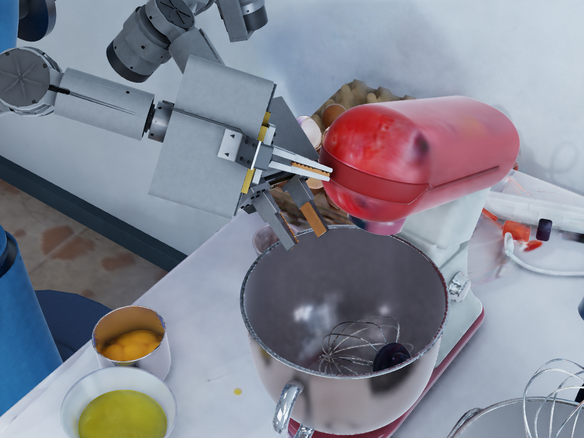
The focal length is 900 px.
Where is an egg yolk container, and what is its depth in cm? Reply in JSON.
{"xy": [113, 341], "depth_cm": 116.6}
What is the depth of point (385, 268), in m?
1.074
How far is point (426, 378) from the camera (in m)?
0.965
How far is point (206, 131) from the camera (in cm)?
83.4
